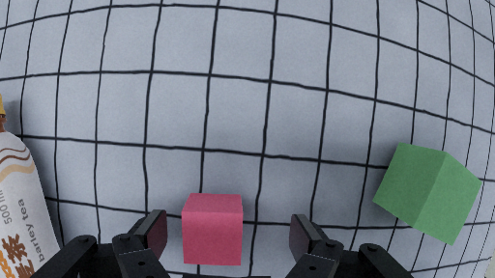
Question: What left-right and up-down translation of the end effector aligns it with point (213, 201), leaving depth alone? Reply in plain English.
Answer: Translate 0.009 m to the left and 0.013 m up.

Question: how far forward along the tool axis is point (213, 201) relative to the finger tips
Reply in plain English.
Answer: 0.008 m more.

